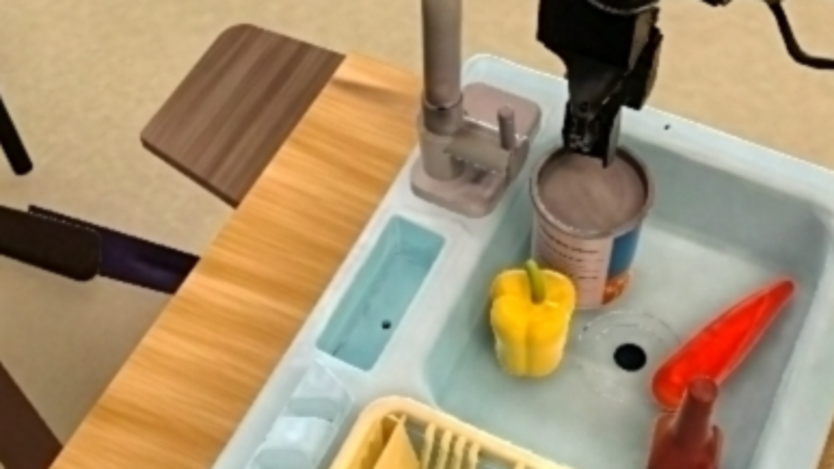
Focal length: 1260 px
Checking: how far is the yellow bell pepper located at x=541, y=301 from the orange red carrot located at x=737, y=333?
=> ~0.113 meters
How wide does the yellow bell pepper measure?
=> Something like 0.042 meters.
